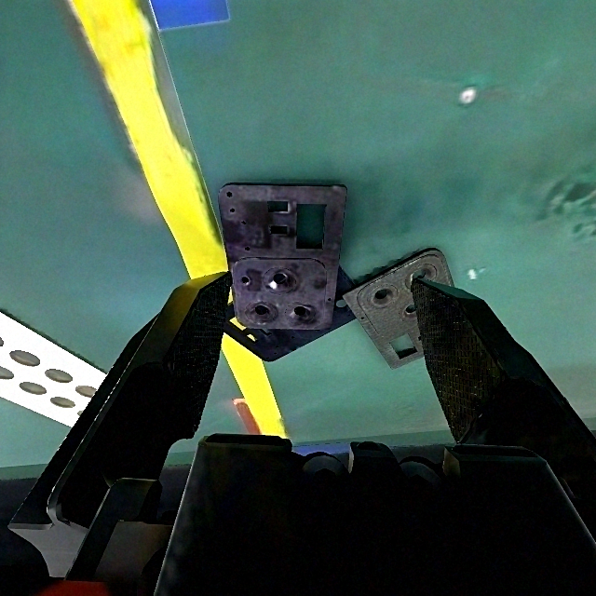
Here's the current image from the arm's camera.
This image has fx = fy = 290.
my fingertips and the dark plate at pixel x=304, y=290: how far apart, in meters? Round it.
0.03 meters
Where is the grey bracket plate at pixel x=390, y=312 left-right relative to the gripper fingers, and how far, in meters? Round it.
0.04 meters to the right
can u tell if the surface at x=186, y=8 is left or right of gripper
left
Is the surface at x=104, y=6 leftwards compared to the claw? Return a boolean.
true
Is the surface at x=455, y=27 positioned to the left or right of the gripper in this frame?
right
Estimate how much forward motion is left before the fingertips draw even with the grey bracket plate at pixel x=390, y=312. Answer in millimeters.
30 millimeters
